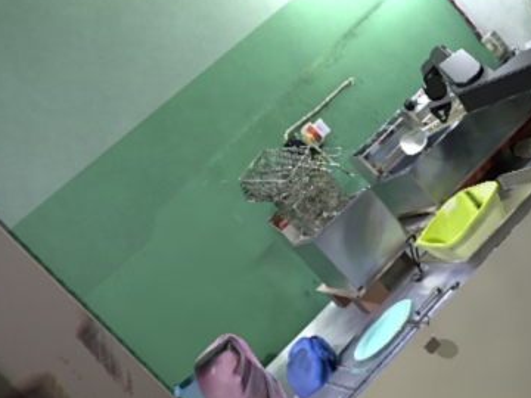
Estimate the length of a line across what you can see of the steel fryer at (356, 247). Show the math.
Physical size ≈ 21.5 cm
Edge pixels: (333, 220), (376, 269)
Apparent size = √((376 − 333)² + (269 − 220)²) = 65 px
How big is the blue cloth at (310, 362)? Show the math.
Physical size ≈ 17.4 cm
Edge pixels: (289, 384), (328, 345)
Apparent size = √((328 − 289)² + (384 − 345)²) = 55 px
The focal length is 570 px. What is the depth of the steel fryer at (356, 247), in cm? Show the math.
Distance from the camera = focal length × physical size ÷ apparent size = 570 × 21.5 ÷ 65 = 188.5 cm
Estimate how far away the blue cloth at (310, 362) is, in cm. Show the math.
Distance from the camera = focal length × physical size ÷ apparent size = 570 × 17.4 ÷ 55 = 180.3 cm
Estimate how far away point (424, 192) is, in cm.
193.4
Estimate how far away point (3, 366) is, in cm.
209.8
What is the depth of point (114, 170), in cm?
229.1
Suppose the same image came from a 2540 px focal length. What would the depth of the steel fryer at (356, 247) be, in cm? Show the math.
Distance from the camera = focal length × physical size ÷ apparent size = 2540 × 21.5 ÷ 65 = 840.2 cm
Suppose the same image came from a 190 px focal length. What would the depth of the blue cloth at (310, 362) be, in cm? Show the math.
Distance from the camera = focal length × physical size ÷ apparent size = 190 × 17.4 ÷ 55 = 60.1 cm
